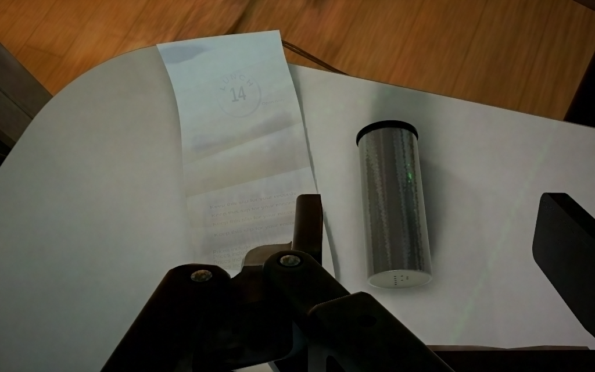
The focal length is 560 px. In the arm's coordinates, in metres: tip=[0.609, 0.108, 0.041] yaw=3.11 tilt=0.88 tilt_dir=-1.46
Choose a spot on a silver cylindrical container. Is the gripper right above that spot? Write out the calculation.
Silver cylindrical container: at (382, 178)
Going straight down, the gripper lands at: (420, 313)
Gap right in the image ≈ -0.015 m
Gap up in the image ≈ 0.061 m
Image right, in the arm's axes = (cos(yaw), sin(yaw)) = (cos(3.11), sin(3.11)) = (-1.000, 0.032)
Image up, in the arm's axes = (-sin(yaw), cos(yaw)) = (-0.032, -1.000)
Move = gap right * image right + gap up * image up = -0.015 * (-1.000, 0.032) + 0.061 * (-0.032, -1.000) = (0.013, -0.061) m
Target = tip + move = (0.609, 0.108) + (0.013, -0.061) = (0.622, 0.047) m
Distance to move = sqrt(0.013^2 + (-0.061)^2) = 0.062 m
Lined up (within 0.02 m)? 0.062 >= 0.02, so no
